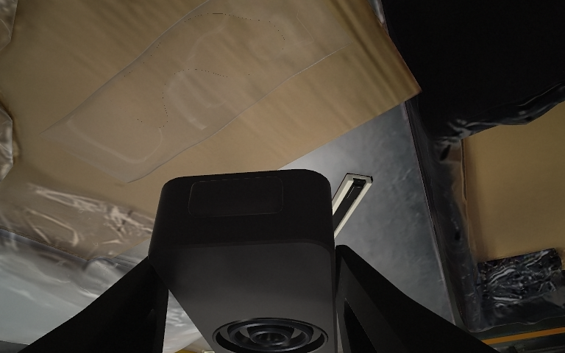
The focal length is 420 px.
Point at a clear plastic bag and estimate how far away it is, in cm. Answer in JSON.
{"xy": [219, 58], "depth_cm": 20.1}
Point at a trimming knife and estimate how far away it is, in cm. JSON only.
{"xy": [343, 202], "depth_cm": 32.9}
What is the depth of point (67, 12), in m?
0.21
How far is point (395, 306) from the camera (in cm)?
7.8
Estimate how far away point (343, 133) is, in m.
0.28
